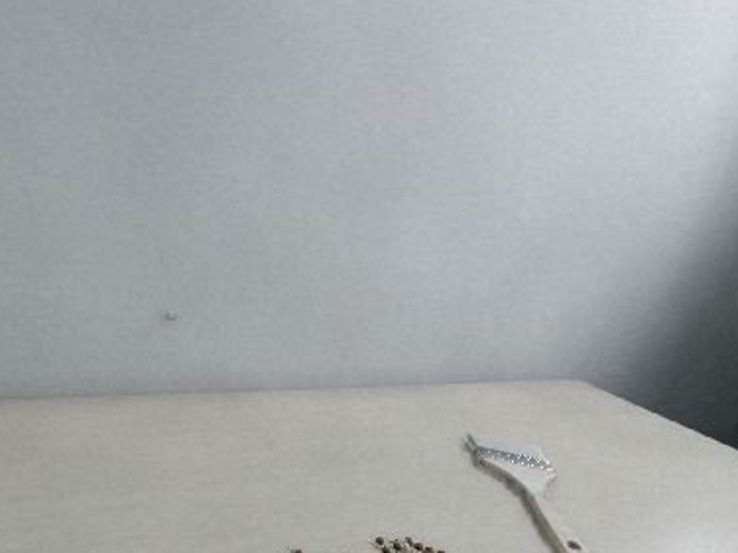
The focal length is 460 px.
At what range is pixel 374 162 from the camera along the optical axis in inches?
28.94

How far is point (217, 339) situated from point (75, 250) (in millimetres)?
239

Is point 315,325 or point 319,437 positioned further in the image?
point 315,325

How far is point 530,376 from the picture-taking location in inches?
41.68

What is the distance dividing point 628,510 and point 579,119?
625 mm

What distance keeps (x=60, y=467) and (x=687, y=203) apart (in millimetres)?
1248

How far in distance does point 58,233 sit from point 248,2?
37.6 cm

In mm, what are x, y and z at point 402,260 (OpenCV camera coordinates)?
(30, -19, 808)

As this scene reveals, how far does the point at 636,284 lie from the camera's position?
1.16 m

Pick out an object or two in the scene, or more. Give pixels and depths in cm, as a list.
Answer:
- paint brush (500, 457): 67.1 cm

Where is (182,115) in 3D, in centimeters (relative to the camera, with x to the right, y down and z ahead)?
(-24.9, -20.5, 55.8)

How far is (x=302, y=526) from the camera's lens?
44.0 centimetres

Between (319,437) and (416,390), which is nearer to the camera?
(319,437)

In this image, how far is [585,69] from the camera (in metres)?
0.92

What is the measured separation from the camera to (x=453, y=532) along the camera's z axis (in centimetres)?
50.3

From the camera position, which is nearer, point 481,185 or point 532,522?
point 532,522

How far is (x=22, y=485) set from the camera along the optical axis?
0.37 meters

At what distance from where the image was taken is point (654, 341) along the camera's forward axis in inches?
49.25
